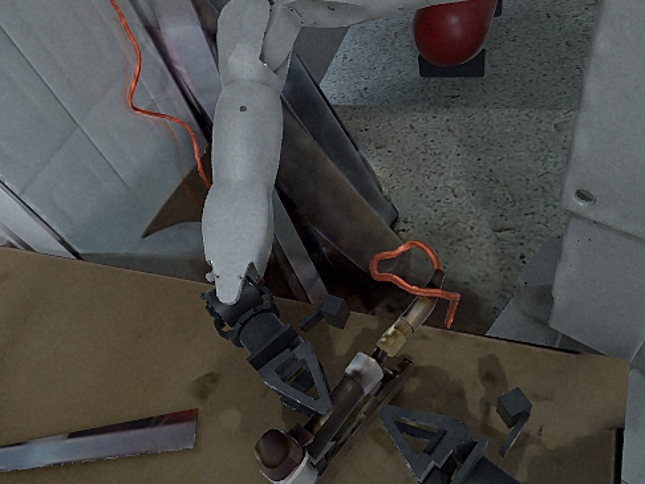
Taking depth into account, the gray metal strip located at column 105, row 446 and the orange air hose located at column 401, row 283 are 19.6 inches apart.
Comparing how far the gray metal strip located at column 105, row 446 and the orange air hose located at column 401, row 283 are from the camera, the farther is the gray metal strip.
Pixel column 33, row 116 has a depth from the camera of 37.4 inches.
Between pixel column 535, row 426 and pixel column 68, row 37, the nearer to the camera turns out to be pixel column 535, row 426.
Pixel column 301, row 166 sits 61.2 inches from the camera.
